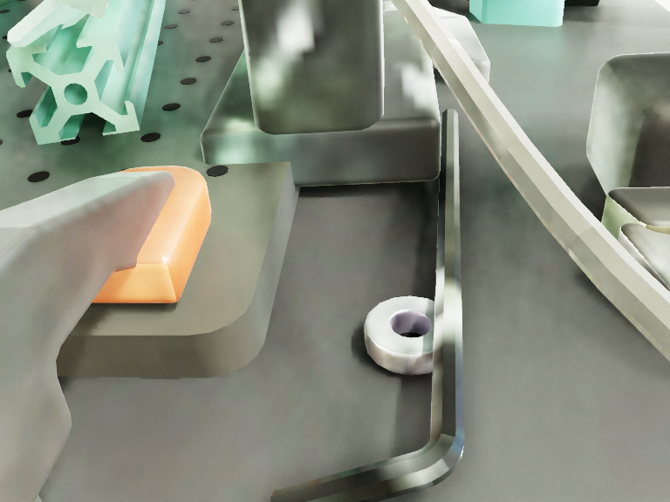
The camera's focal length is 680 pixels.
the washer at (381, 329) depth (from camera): 13.7 cm
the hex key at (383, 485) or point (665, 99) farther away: Point (665, 99)
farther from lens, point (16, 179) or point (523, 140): Point (16, 179)
